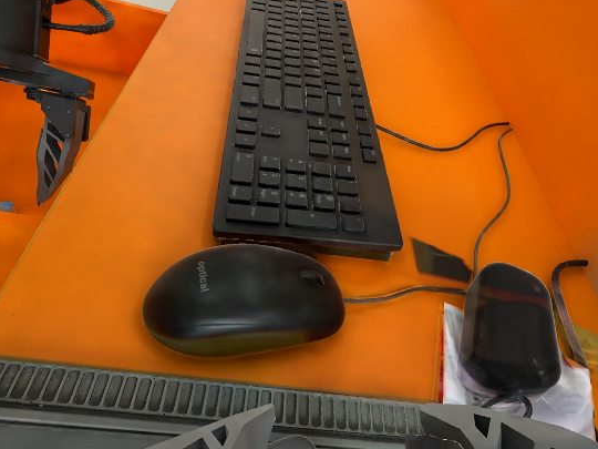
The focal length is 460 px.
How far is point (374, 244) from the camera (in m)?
0.304
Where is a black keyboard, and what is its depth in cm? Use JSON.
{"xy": [310, 126], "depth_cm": 37.9}
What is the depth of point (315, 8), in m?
0.563
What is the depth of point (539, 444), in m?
0.083
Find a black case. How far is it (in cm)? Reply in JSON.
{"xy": [513, 368], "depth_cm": 24.2}
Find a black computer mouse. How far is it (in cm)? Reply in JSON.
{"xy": [181, 306], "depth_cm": 23.1}
